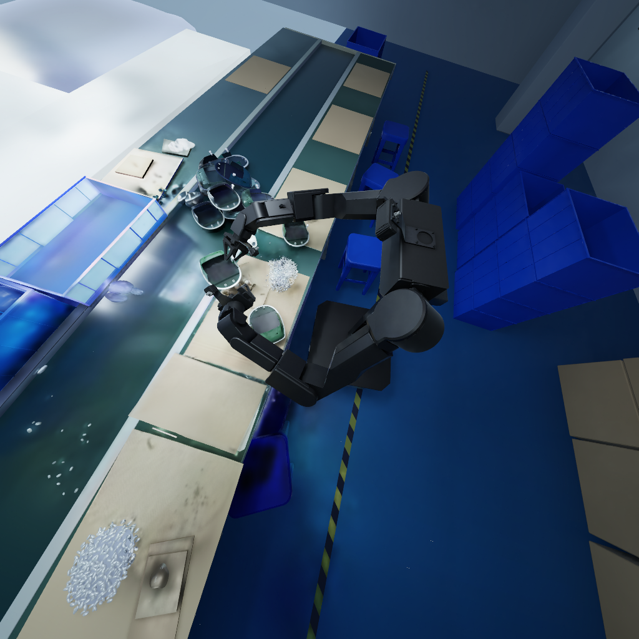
Determine whether the green housing at pixel x=229, y=278 is positioned at a distance of less than 0.34 m from the camera.
A) Yes
B) No
B) No
Estimate the distance from the camera to the spot at x=90, y=367.
A) 0.394 m
B) 0.730 m
C) 1.352 m
D) 0.213 m
B) 0.730 m
Which of the two, the spot at x=330, y=143 or the blue parts bin at pixel x=53, y=251, is further from the camera?
A) the blue parts bin at pixel x=53, y=251
B) the spot at x=330, y=143
B) the spot at x=330, y=143
For this image, is the spot at x=519, y=296 less than 0.6 m away from the camera?
A) No
B) Yes
A) No
What's the spatial distance between the spot at x=150, y=365 and the blue parts bin at pixel x=53, y=251?
A) 0.731 m
B) 0.395 m
C) 2.509 m
D) 1.355 m
A) 0.731 m
